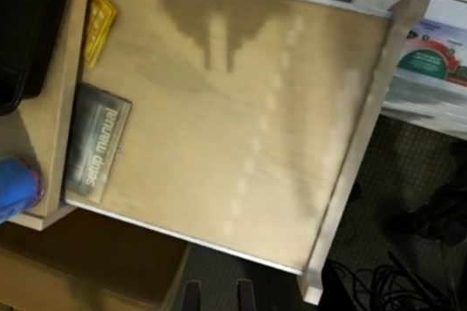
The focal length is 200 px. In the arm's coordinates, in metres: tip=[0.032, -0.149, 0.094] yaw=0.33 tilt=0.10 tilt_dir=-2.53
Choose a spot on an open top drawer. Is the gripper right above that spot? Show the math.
Open top drawer: pixel (277, 83)
Where the gripper would land: (233, 179)
Gap right in the image ≈ 0.054 m
Gap up in the image ≈ 0.127 m
Image right, in the arm's axes = (cos(yaw), sin(yaw)) = (cos(0.33), sin(0.33)) = (0.946, 0.324)
Image up, in the arm's axes = (-sin(yaw), cos(yaw)) = (-0.324, 0.946)
Move = gap right · image right + gap up · image up = 0.054 · (0.946, 0.324) + 0.127 · (-0.324, 0.946) = (0.010, 0.138) m
Target = tip + move = (0.032, -0.149) + (0.010, 0.138) = (0.042, -0.011) m
Distance to move = √(0.010² + 0.138²) = 0.138 m
Lined up (within 0.02 m)? 0.138 ≥ 0.02, so no
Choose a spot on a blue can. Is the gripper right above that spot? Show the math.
Blue can: pixel (11, 184)
Where the gripper would land: (233, 179)
Gap right in the image ≈ -0.247 m
Gap up in the image ≈ 0.012 m (measured in the arm's xy plane; from this camera angle, the point appears below the landing spot)
Image right, in the arm's axes = (cos(yaw), sin(yaw)) = (cos(0.33), sin(0.33)) = (0.946, 0.324)
Image up, in the arm's axes = (-sin(yaw), cos(yaw)) = (-0.324, 0.946)
Move = gap right · image right + gap up · image up = -0.247 · (0.946, 0.324) + 0.012 · (-0.324, 0.946) = (-0.238, -0.069) m
Target = tip + move = (0.032, -0.149) + (-0.238, -0.069) = (-0.206, -0.218) m
Distance to move = √((-0.238)² + (-0.069)²) = 0.248 m
Lined up (within 0.02 m)? 0.248 ≥ 0.02, so no
